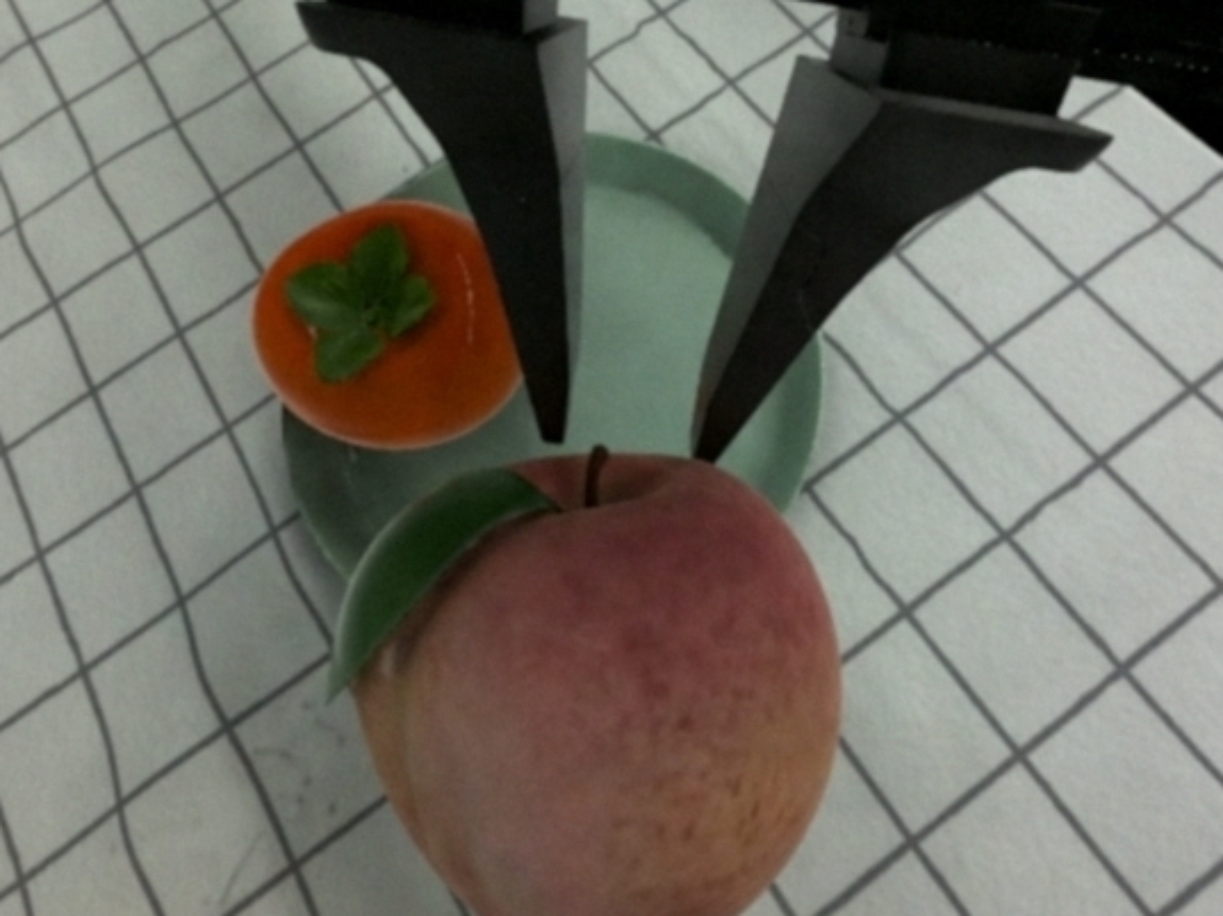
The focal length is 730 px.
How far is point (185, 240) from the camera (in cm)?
30.3
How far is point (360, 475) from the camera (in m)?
0.257
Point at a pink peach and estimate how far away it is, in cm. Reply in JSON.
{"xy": [650, 771], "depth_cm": 8.6}
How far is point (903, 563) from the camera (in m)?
0.230
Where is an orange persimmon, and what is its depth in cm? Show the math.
Position in the image: (381, 313)
Endpoints: (342, 211), (415, 448)
Span in pixels = √((415 - 342)² + (448 - 211)²) = 248 px
Real span ≈ 7.8 cm
Depth = focal length · real span / span in pixels = 730 · 7.8 / 248 = 23.0 cm
